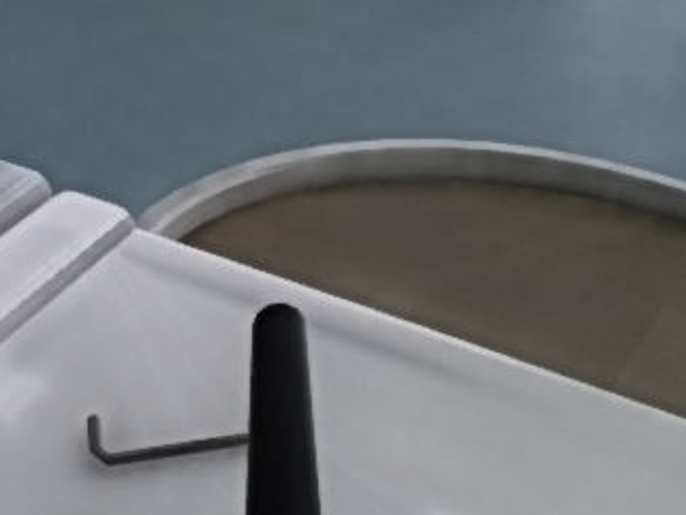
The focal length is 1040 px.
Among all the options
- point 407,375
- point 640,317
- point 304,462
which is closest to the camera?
point 304,462

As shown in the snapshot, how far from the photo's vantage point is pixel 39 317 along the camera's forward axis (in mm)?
242

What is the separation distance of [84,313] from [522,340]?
447 mm

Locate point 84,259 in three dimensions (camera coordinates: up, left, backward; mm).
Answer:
(-1, 64, -256)

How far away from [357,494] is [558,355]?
0.461 meters

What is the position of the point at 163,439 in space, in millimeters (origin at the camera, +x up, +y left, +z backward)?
(-38, 37, -211)

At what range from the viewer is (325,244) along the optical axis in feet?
2.406

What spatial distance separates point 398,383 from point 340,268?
1.591 feet

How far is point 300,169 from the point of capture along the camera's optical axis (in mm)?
780

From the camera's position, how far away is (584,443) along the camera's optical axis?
214 millimetres

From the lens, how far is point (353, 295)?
687mm

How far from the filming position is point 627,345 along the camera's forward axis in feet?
2.144

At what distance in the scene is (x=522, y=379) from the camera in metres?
0.230

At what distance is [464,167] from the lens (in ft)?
2.611

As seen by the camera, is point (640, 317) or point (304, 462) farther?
point (640, 317)

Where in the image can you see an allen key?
[176,449]

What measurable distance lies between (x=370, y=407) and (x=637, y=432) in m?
0.055
